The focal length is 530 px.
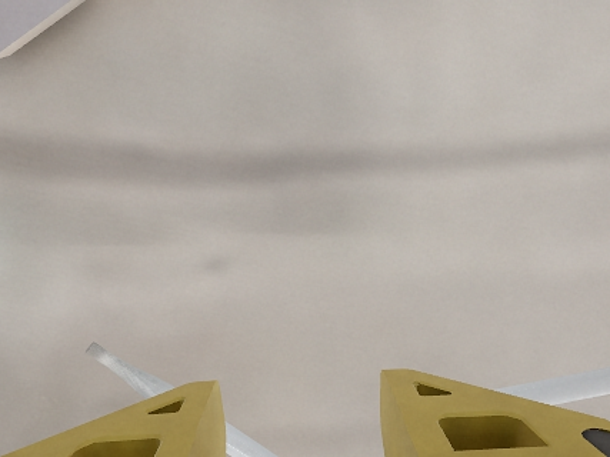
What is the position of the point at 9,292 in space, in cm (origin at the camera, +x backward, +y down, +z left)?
(-13.0, 1.6, 7.4)

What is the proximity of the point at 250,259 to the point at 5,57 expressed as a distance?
0.068 m

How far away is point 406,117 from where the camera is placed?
11.6cm

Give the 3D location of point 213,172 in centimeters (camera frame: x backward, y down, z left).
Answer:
(-12.0, -1.3, 2.1)

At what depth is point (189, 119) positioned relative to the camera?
114mm

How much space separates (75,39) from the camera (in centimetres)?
10.6

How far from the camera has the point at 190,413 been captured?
74mm

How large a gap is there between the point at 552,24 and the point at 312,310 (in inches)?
3.32

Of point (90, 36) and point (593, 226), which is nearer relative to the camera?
point (90, 36)

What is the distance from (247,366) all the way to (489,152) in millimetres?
83

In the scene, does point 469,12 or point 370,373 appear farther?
point 370,373

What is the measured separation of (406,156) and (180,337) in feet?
0.243

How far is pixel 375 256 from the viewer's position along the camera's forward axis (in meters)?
0.131

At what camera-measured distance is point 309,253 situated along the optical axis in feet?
0.425

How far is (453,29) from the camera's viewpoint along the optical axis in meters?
0.109

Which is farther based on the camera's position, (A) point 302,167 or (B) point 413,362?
(B) point 413,362

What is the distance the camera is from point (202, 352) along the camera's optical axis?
0.141m
